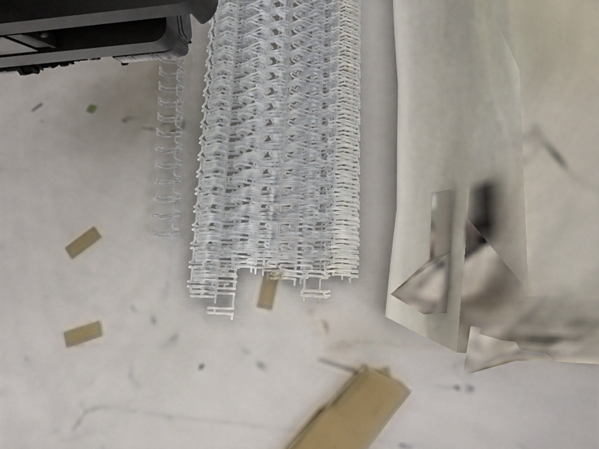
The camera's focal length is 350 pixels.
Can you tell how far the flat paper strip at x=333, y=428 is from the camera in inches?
5.7in.

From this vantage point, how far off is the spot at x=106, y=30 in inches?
3.6in.

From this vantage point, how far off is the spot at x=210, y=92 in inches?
7.0in.

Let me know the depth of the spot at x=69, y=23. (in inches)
3.1in.

